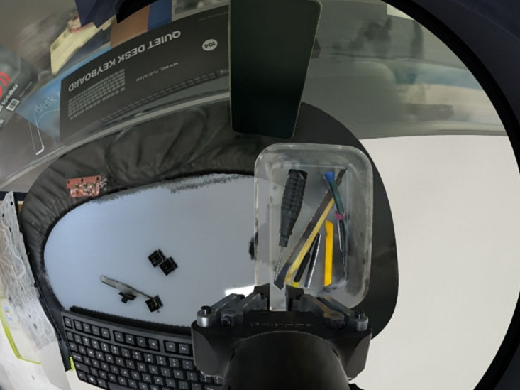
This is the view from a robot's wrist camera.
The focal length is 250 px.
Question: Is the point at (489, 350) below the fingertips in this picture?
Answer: yes

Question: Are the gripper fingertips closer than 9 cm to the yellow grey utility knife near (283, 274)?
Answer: yes

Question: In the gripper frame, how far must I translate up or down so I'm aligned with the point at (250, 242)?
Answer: up by 3.4 cm

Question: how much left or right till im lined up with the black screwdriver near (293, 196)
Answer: right by 1.7 cm

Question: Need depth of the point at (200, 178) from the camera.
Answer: 28.4 cm

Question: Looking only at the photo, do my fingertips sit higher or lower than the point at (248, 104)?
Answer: lower

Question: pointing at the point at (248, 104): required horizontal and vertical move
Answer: left by 2.9 cm, up by 17.9 cm

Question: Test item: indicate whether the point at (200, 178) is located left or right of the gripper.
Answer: left

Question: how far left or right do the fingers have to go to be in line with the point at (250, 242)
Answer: left by 3.0 cm

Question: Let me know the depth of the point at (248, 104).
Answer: 23.3 cm

